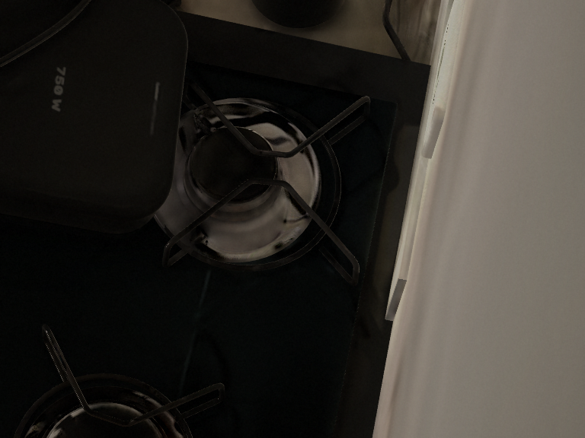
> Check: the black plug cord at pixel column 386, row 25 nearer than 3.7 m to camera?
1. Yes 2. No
1
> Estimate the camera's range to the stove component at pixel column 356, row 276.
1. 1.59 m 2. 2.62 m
1
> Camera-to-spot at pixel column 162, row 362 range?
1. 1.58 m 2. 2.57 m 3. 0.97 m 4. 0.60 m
1
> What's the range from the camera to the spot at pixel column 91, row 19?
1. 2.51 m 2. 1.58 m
2
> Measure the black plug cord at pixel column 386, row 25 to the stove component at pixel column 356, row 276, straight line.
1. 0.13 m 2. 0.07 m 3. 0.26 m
3
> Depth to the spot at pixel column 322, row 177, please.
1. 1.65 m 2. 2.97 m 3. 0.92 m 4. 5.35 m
1
